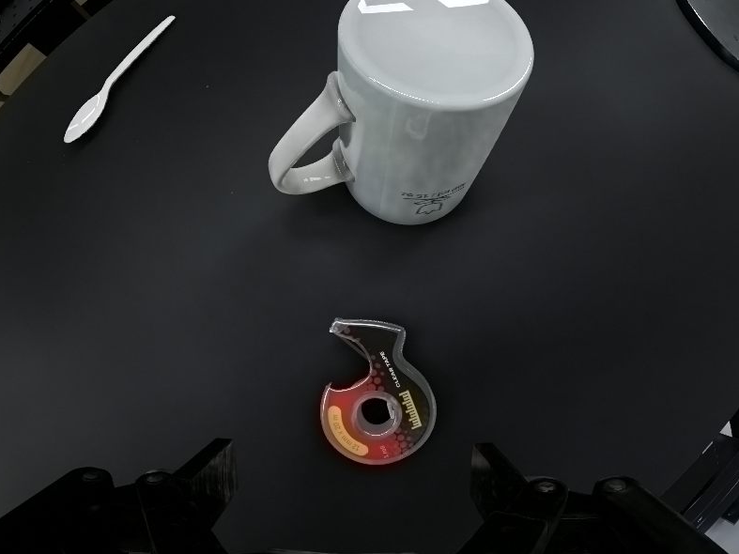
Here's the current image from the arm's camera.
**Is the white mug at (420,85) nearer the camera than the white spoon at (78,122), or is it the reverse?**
The white mug.

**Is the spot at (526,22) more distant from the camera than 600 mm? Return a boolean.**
False

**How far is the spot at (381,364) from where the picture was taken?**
Around 208 mm.

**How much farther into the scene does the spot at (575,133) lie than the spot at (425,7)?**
Around 128 mm.

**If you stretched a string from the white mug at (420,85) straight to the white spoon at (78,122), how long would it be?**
Around 305 mm.

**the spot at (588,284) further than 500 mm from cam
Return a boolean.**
False

